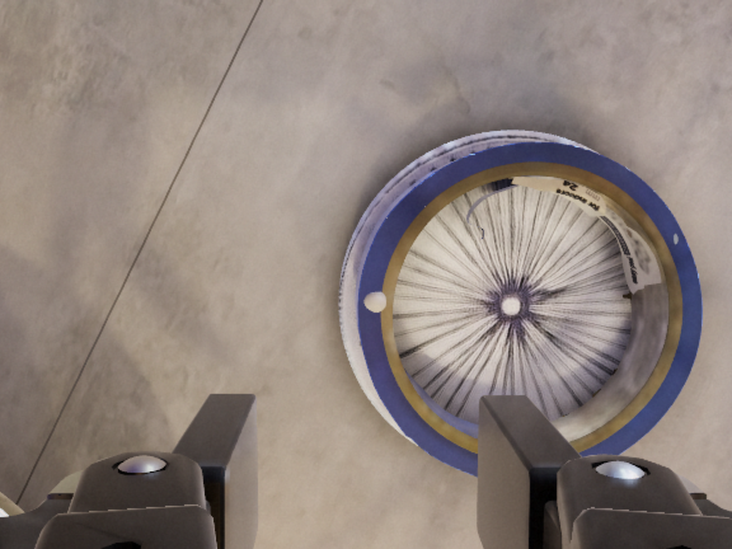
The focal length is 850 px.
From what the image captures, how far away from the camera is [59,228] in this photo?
259mm

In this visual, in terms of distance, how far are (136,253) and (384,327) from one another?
8.3cm

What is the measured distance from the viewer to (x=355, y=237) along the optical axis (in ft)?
0.836

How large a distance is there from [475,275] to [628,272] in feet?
0.146

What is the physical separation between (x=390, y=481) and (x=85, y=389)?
100mm

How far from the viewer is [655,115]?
0.866 feet

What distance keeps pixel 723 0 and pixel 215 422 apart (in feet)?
0.735

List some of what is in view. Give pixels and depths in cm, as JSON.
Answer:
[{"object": "blue tape", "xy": [627, 203], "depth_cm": 23.2}]

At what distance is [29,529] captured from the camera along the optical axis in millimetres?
81

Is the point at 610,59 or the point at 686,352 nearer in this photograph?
the point at 686,352

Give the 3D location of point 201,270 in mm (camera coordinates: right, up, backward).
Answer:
(-51, 1, -262)

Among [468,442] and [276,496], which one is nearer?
[468,442]

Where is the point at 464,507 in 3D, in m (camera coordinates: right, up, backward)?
(0.031, -0.074, -0.271)

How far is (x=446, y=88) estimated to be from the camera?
10.26 inches

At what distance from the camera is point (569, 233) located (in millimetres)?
257

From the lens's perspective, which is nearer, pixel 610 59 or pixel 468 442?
pixel 468 442

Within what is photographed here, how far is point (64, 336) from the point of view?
0.261 meters

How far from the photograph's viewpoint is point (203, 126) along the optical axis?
258 mm
